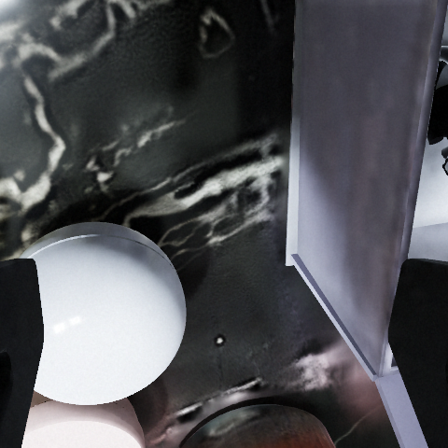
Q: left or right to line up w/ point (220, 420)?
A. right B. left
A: A
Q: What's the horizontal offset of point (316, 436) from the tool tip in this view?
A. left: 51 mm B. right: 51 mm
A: B
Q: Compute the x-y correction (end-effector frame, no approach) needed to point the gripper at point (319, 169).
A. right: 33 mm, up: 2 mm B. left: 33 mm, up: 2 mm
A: A
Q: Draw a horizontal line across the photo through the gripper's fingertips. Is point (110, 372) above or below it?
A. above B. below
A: B
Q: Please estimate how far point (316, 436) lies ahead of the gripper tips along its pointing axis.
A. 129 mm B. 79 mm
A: B
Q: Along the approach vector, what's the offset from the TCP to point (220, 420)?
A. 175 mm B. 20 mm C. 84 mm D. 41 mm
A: C
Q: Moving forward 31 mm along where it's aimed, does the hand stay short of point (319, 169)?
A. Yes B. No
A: A
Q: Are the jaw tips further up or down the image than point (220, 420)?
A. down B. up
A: B
